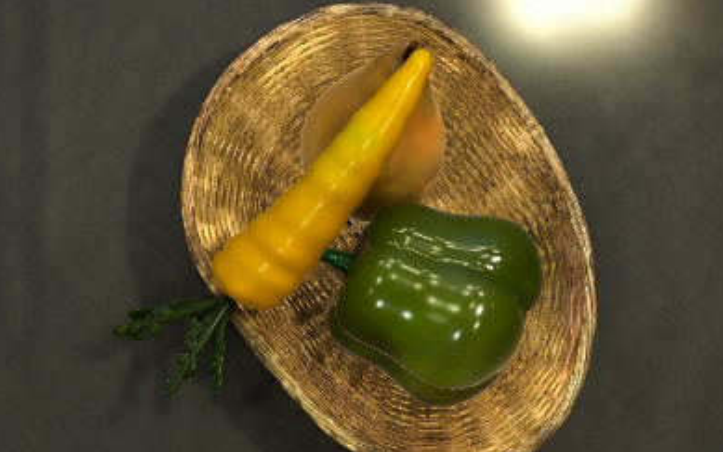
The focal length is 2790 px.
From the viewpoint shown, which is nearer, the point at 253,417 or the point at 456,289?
the point at 456,289

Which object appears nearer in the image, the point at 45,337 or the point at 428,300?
the point at 428,300

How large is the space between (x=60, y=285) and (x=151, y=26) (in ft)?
0.431

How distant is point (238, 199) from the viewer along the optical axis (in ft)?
4.228

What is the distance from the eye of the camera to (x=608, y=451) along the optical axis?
4.280ft

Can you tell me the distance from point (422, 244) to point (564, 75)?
0.145m

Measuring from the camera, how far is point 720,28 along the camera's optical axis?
1.335m

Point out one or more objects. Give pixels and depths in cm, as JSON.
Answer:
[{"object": "green bell pepper", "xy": [430, 315], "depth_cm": 122.1}, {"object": "yellow-orange carrot", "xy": [315, 201], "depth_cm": 121.4}]

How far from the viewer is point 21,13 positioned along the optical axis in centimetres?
133.4

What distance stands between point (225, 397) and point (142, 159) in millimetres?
120

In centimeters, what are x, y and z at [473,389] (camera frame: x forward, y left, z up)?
(125.5, -5.0, -7.4)

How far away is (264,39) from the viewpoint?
1.263m

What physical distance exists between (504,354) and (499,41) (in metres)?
0.176

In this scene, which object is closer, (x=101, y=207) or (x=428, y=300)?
(x=428, y=300)

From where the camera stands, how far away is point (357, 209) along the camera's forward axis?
1264 millimetres

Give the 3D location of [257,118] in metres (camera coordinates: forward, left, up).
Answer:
(1.290, 0.048, 0.050)

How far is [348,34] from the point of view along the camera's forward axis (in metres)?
1.281

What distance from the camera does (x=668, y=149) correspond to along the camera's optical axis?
132.6 cm
